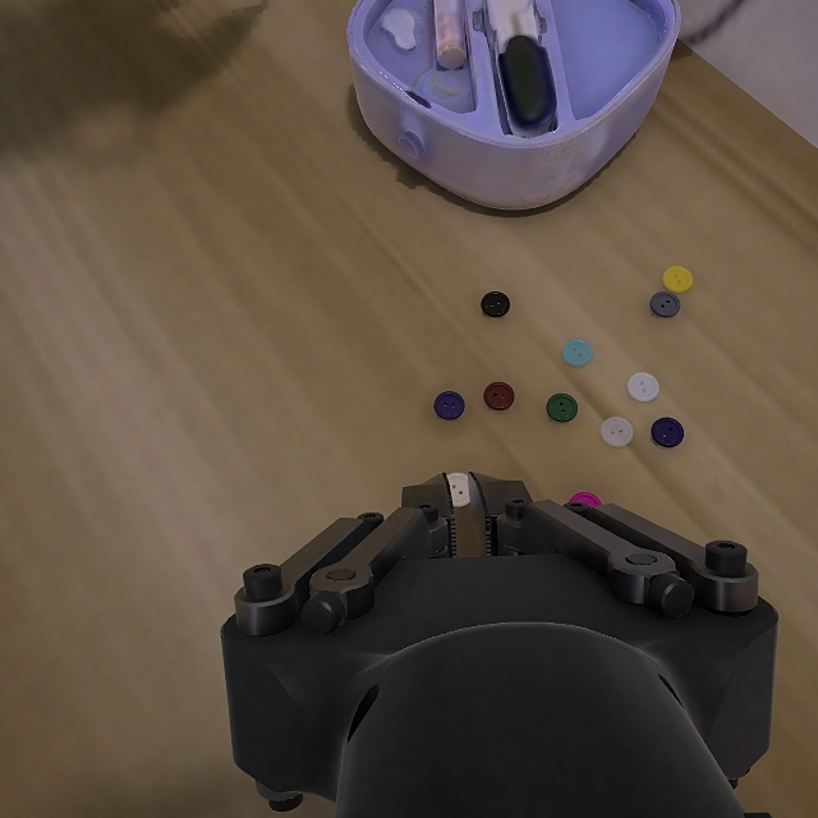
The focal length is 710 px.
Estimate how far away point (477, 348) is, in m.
0.273
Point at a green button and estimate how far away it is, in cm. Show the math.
Position in the image: (552, 408)
Edges: (546, 408), (577, 408)
Span in the image = 577 - 546 = 31 px
True span: about 1.1 cm
Depth = focal length * true span / span in the image = 710 * 1.1 / 31 = 25.2 cm
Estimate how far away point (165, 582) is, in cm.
24.3
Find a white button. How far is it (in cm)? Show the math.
Position in the image: (651, 385)
Edges: (627, 386), (659, 386)
Span in the image = 659 - 627 = 32 px
True span: about 1.1 cm
Depth = focal length * true span / span in the image = 710 * 1.1 / 32 = 24.4 cm
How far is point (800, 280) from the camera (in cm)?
27.7
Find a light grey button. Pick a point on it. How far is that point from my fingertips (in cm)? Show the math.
Where the fingertips would meet: pixel (456, 480), depth: about 23.5 cm
Light grey button: pixel (606, 426), depth: about 25.5 cm
Ahead = object depth - fingertip depth = 25.5 - 23.5 = 2.0 cm
Right of the fingertips: about 5.5 cm
Down from the fingertips: about -1.7 cm
Total distance = sqrt(ahead^2 + right^2 + down^2) = sqrt(2.0^2 + 5.5^2 + (-1.7)^2) = 6.1 cm
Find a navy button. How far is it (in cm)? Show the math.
Position in the image: (672, 435)
Edges: (650, 432), (683, 432)
Span in the image = 683 - 650 = 33 px
True span: about 1.2 cm
Depth = focal length * true span / span in the image = 710 * 1.2 / 33 = 25.8 cm
